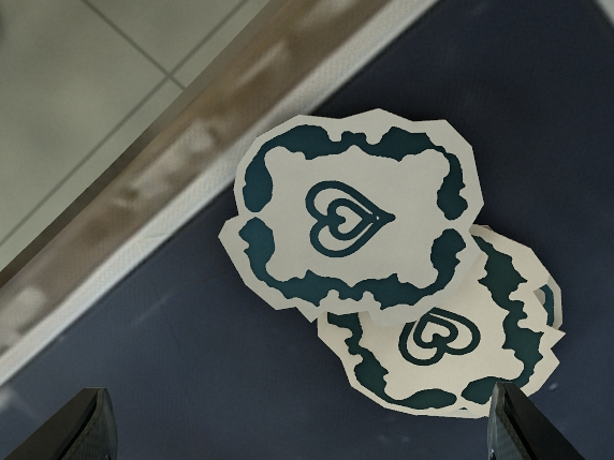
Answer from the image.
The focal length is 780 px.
The emblem tag at (375,189) - right of the hand or not?

yes

Which way is point (93,202) from the gripper, left or right?

left

Tool tip moves 80 mm along its heading. Still short of the emblem tag at (375,189) afterwards?

no

How far ahead of the fingertips, in the direction they point, is point (93,202) (mm)?

52 mm

Moving forward 26 mm along where it's aimed, does the hand stay short of point (465,412)?

yes

Point (466,356), relative to the gripper: left side or right side?

right

Would a 100 mm advance of the TCP along its approach vector fall short of point (466,356)?

no

